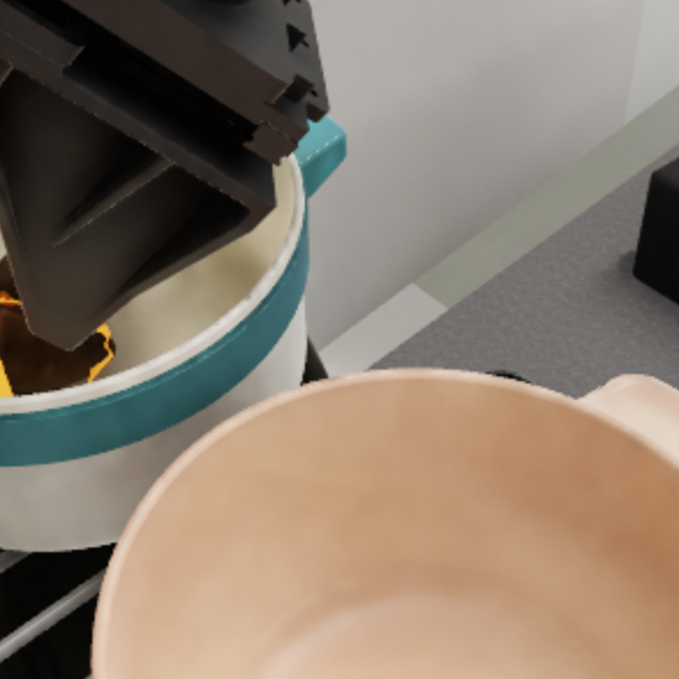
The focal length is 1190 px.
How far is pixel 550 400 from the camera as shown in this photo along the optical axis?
0.250 m

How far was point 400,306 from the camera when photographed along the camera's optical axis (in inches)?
57.26

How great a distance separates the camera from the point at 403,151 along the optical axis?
52.22 inches

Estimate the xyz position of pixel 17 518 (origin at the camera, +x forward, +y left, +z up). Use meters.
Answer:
(0.266, 0.072, -0.039)

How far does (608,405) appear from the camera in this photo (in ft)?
0.826

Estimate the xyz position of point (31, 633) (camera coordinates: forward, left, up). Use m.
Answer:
(0.270, 0.069, -0.065)

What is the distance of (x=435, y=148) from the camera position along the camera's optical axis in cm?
137.7

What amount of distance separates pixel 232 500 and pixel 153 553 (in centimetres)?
2.5

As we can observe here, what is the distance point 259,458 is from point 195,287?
0.099 m

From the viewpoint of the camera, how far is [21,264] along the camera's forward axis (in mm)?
264

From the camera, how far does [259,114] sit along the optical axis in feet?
0.722

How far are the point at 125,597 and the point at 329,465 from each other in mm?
60

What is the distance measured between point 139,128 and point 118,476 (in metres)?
0.081

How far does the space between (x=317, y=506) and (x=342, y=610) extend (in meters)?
0.023

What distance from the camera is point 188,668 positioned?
0.246m

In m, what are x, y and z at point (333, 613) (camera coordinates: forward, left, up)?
(0.269, 0.002, -0.059)

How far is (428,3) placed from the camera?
1226 millimetres
